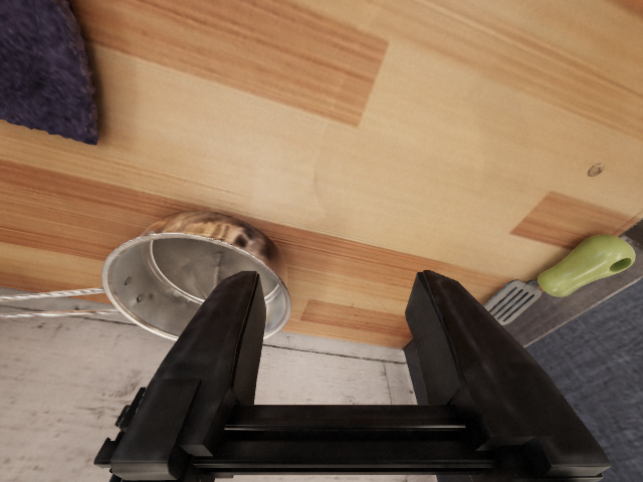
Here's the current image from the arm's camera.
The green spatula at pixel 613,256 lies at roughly 131 mm from the camera.
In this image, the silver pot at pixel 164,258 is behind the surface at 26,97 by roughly 64 mm.
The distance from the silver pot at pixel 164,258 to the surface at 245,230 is 67 mm.
